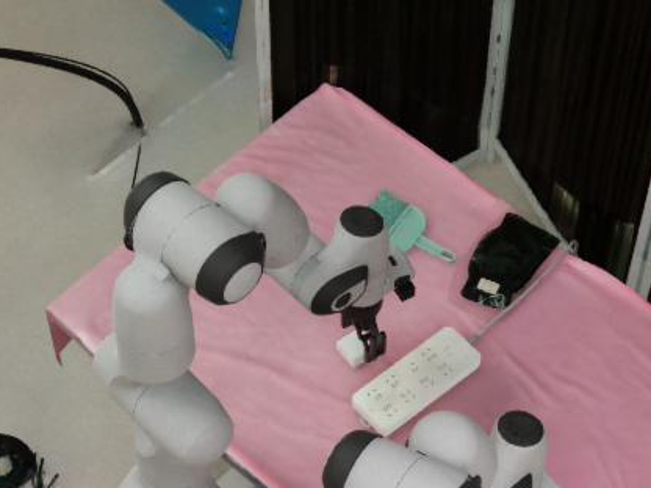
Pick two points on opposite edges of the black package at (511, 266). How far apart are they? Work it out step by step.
Real span ≈ 13.2 cm
Edges: (475, 240), (532, 282)
Apparent span = √((532 - 475)² + (282 - 240)²) = 71 px
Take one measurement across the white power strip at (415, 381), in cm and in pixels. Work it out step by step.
Real span ≈ 9.6 cm
Edges: (399, 359), (431, 403)
Apparent span = √((431 - 399)² + (403 - 359)²) = 54 px
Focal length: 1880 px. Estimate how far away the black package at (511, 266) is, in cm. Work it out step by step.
Depth = focal length · real span / apparent span = 1880 · 13.2 / 71 = 349.5 cm
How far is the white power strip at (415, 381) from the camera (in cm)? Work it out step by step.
Depth = focal length · real span / apparent span = 1880 · 9.6 / 54 = 334.2 cm
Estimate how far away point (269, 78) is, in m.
3.724
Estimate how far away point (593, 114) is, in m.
3.910
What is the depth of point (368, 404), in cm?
316.8
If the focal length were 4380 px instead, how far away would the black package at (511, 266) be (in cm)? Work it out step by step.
Depth = focal length · real span / apparent span = 4380 · 13.2 / 71 = 814.3 cm
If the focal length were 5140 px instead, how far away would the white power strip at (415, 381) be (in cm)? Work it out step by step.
Depth = focal length · real span / apparent span = 5140 · 9.6 / 54 = 913.8 cm
